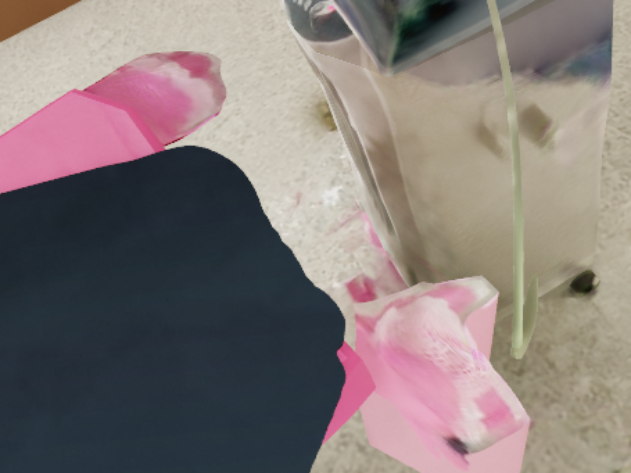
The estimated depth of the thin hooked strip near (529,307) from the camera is 29.1 cm.
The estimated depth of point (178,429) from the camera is 39.3 cm.
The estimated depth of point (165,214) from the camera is 46.2 cm.
